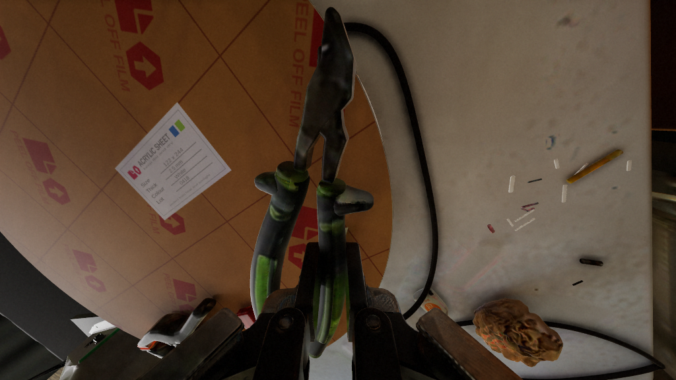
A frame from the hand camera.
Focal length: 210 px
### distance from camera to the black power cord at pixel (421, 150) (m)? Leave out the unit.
0.212

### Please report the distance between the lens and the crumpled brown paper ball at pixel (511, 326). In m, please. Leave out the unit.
0.232

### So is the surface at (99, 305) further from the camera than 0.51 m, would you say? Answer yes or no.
no

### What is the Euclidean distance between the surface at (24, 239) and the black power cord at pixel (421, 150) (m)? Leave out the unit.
0.495

